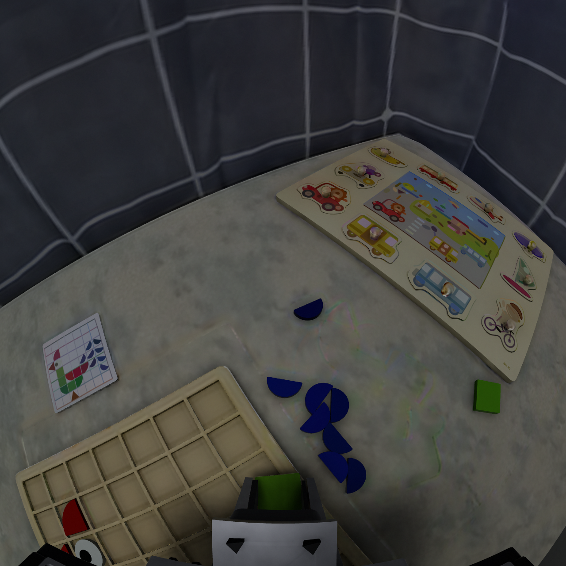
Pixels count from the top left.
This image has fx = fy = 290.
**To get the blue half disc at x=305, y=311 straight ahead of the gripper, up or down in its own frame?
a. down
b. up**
b

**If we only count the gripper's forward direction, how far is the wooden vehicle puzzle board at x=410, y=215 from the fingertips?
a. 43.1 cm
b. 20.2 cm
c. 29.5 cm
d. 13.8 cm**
d

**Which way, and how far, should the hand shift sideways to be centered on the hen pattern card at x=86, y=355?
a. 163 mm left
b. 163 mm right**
a

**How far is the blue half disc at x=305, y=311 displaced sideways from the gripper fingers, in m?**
0.019 m right

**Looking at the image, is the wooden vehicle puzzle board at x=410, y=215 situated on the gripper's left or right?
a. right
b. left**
a

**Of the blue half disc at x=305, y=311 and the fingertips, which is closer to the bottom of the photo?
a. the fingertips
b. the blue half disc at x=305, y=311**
a

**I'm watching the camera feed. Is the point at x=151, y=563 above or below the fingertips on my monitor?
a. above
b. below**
b

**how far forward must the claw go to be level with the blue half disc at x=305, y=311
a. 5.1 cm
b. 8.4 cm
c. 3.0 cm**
b

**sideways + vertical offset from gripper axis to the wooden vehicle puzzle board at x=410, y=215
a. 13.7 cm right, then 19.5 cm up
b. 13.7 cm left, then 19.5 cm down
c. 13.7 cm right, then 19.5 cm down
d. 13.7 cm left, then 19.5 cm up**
a

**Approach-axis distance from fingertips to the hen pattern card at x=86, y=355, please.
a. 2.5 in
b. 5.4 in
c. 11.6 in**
a

